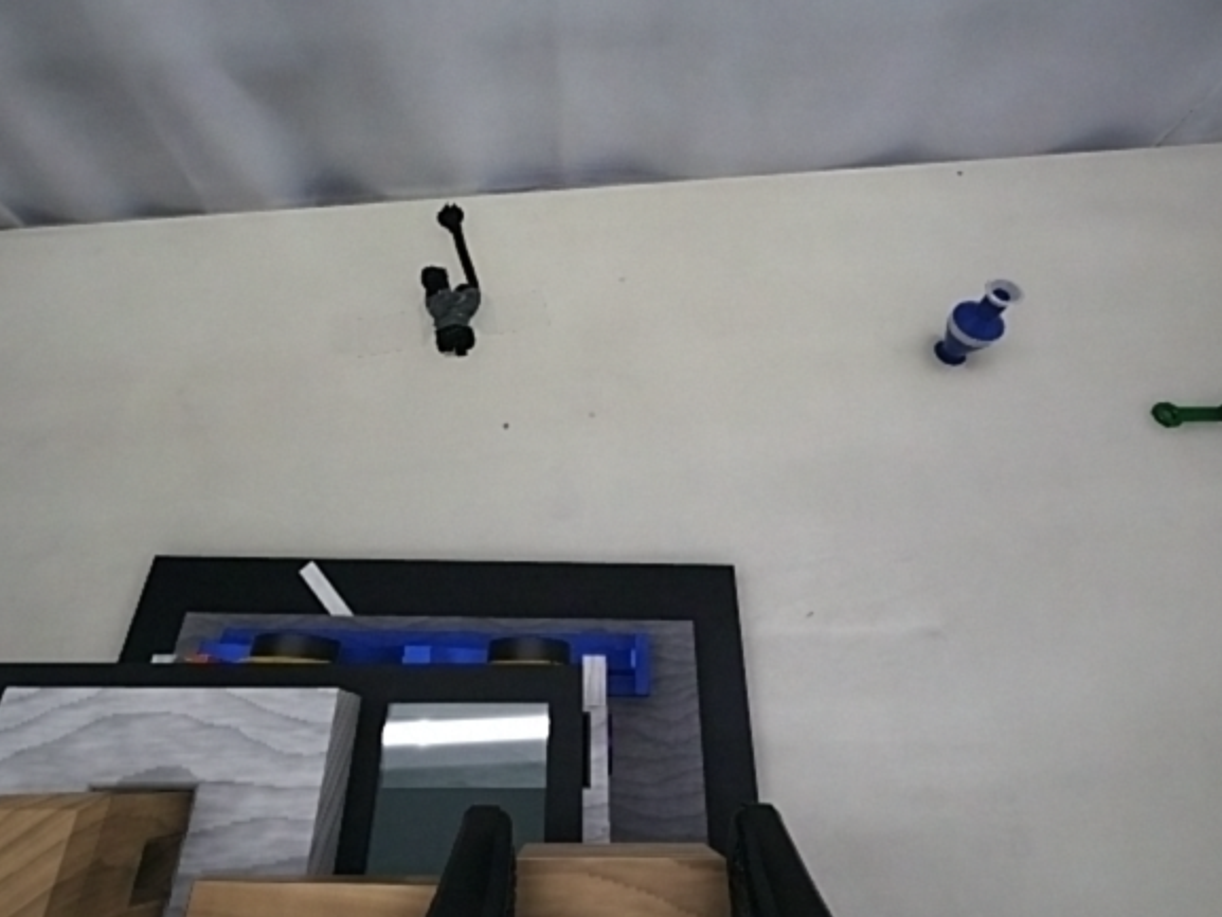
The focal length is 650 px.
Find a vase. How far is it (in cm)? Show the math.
Position in the image: (962, 339)
Opposite edges: (939, 359), (1016, 282)
Size in the image = √((1016 - 939)² + (359 - 282)²) = 109 px
Real size ≈ 6.5 cm
Depth = focal length · real size / size in the image = 650 · 6.5 / 109 = 38.8 cm
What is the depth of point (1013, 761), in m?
0.299
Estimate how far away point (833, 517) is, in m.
0.358
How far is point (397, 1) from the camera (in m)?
0.365
